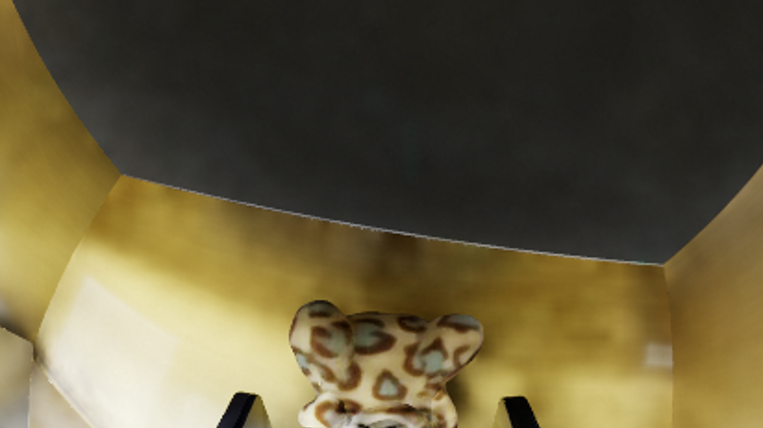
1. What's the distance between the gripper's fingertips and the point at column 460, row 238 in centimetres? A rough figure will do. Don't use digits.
Seven centimetres.
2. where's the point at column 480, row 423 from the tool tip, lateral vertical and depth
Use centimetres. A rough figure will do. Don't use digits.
Three centimetres right, then two centimetres down, then one centimetre forward.
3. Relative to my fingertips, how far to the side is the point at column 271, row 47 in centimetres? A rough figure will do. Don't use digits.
Three centimetres left.
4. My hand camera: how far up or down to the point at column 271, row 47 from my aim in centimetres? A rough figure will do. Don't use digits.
Nine centimetres up.
